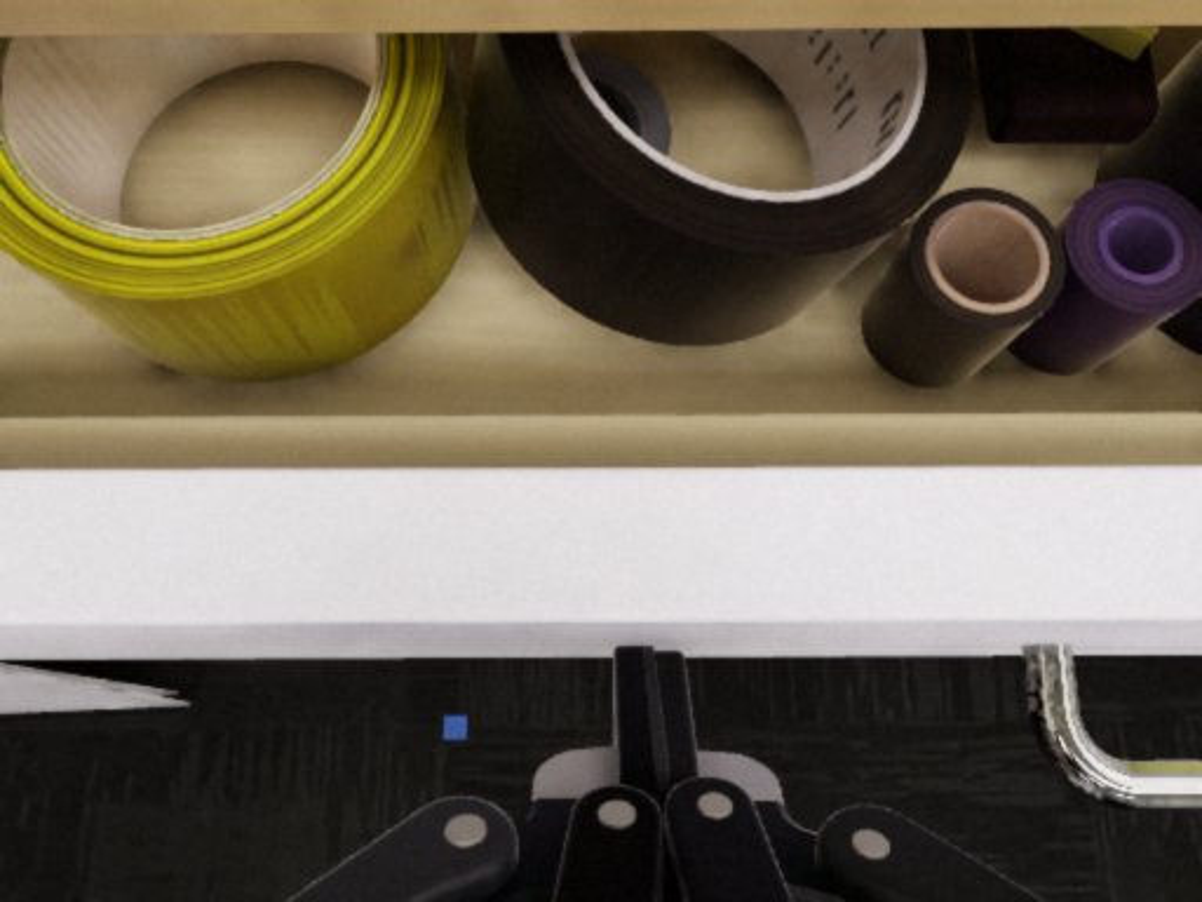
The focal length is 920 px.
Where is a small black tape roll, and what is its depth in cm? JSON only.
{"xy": [984, 280], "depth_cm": 21.7}
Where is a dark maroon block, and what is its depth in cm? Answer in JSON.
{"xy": [1090, 102], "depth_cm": 20.1}
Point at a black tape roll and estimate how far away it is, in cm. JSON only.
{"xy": [588, 247], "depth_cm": 18.5}
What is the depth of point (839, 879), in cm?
10.9
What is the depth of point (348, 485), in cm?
10.9
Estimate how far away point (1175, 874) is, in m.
0.87
